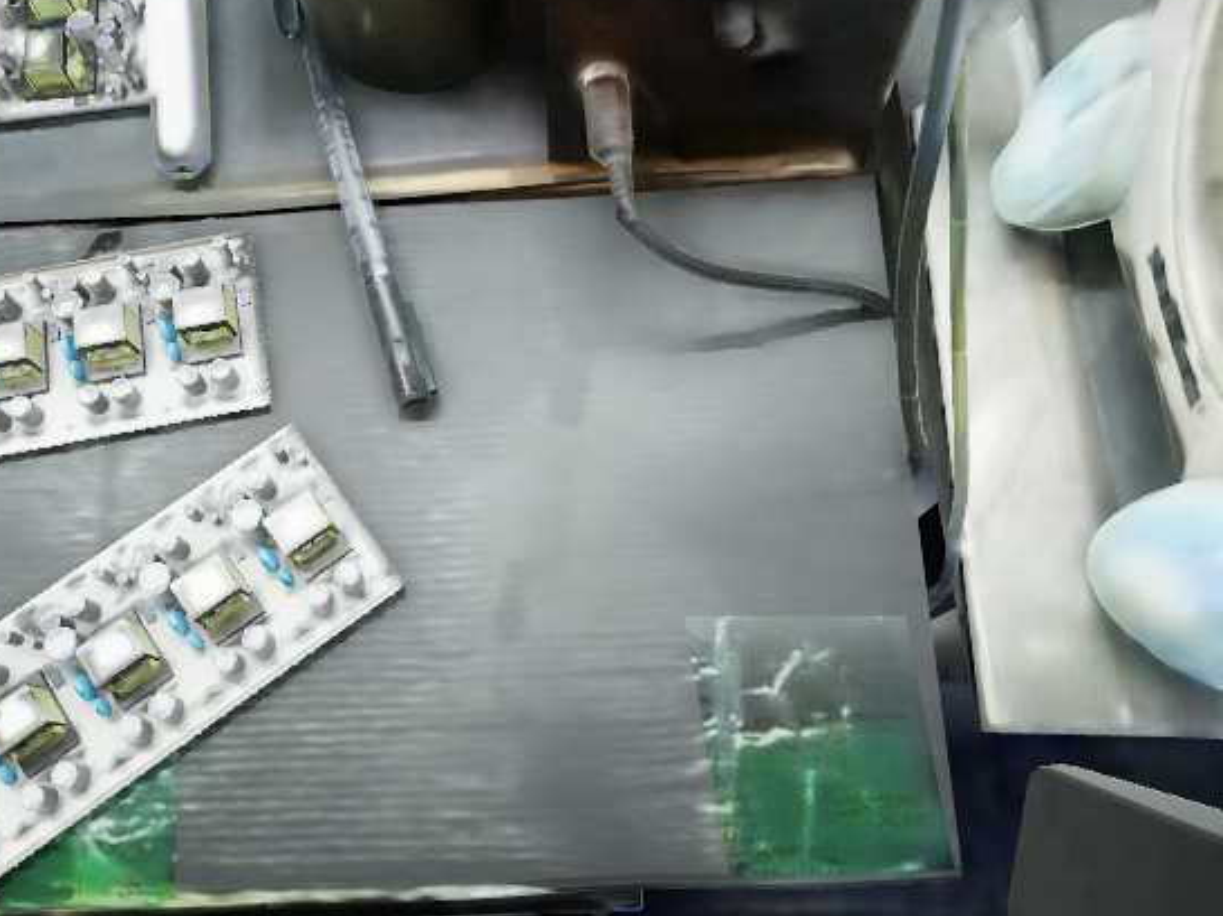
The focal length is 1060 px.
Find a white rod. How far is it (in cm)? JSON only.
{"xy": [173, 39], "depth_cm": 39.2}
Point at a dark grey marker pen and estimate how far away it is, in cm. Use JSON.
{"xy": [366, 258], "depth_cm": 36.5}
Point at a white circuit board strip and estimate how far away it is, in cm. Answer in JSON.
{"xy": [23, 359], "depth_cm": 35.1}
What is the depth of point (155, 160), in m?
0.383
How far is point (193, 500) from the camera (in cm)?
34.8
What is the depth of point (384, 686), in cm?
33.1
